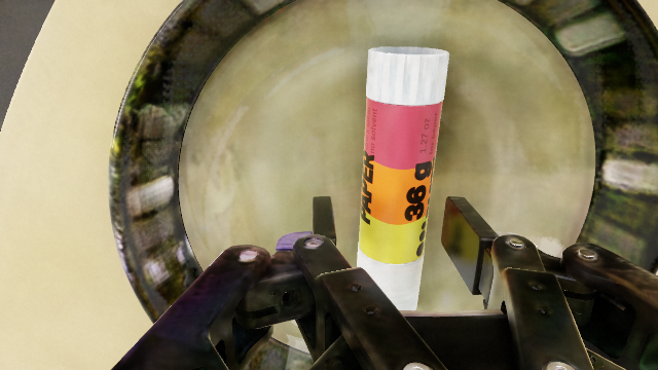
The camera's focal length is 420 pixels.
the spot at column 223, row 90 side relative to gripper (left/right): left
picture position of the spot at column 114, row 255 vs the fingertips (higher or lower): lower
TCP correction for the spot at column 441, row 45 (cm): 2.2 right, 6.5 up
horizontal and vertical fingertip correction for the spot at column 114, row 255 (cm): 13.2 left, 3.8 down
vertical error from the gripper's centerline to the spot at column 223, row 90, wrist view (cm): 5.0 up
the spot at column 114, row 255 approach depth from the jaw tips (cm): 3.8
